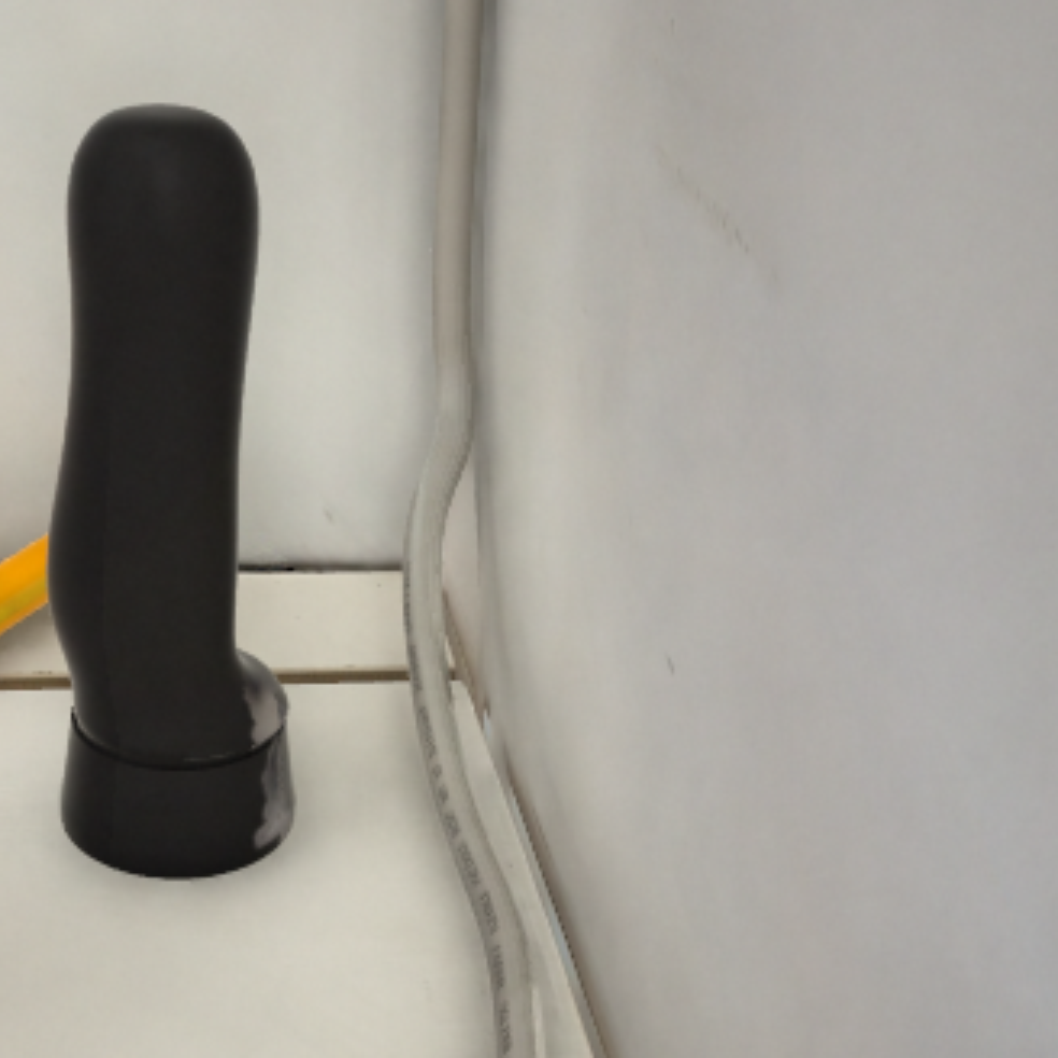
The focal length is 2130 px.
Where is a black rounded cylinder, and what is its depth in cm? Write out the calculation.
Position in the image: (159, 462)
Endpoints: (135, 106), (182, 880)
Apparent span = sqrt((182 - 135)^2 + (880 - 106)^2) = 775 px
Actual span: about 14.4 cm
Distance = focal length * actual span / apparent span = 2130 * 14.4 / 775 = 39.6 cm
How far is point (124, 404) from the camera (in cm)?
36.5
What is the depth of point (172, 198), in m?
0.349
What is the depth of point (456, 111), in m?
0.456
